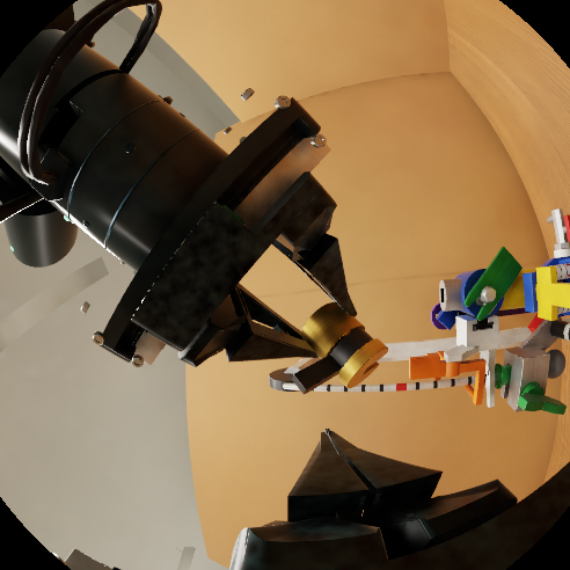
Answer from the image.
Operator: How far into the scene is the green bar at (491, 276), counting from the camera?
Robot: roughly 11.5 centimeters
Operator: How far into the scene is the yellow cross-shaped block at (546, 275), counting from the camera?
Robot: roughly 8.0 centimeters
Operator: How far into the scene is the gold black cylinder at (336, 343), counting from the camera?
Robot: roughly 11.0 centimeters
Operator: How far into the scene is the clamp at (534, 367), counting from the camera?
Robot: roughly 9.7 centimeters
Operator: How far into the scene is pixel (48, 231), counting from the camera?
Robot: roughly 8.2 centimeters
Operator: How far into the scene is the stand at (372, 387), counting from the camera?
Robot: roughly 16.7 centimeters
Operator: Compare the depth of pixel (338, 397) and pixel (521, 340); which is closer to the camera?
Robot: pixel (521, 340)
